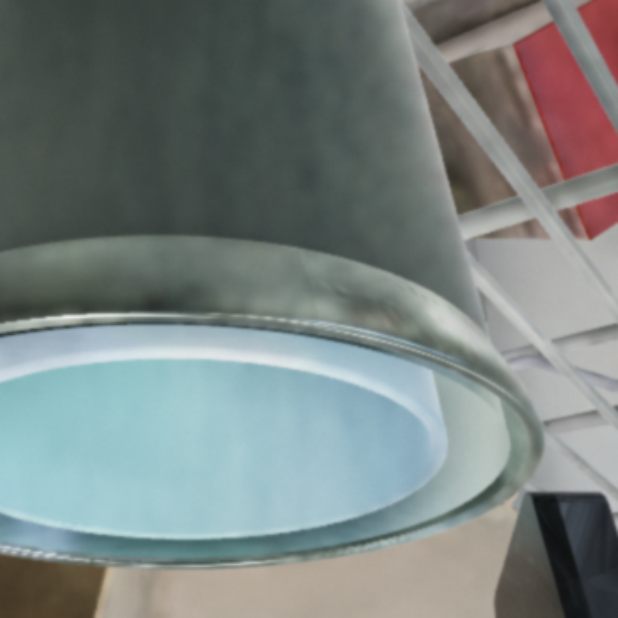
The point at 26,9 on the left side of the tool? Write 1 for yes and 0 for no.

1

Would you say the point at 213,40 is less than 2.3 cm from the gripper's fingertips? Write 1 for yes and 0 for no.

0

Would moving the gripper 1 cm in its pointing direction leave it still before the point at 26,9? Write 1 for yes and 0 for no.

1

